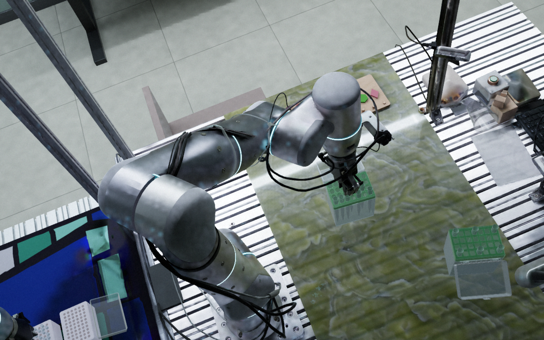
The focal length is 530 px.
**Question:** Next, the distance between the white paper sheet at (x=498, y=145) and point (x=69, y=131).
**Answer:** 2.22 m

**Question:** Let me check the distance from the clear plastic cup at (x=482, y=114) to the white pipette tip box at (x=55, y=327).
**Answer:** 1.46 m

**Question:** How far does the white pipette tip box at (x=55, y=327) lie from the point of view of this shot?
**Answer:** 1.60 m

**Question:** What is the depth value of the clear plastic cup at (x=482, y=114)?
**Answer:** 1.61 m

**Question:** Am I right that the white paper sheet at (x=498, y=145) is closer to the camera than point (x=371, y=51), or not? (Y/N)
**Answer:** Y

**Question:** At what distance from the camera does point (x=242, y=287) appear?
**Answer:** 0.99 m

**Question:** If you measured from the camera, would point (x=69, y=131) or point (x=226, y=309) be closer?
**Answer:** point (x=226, y=309)

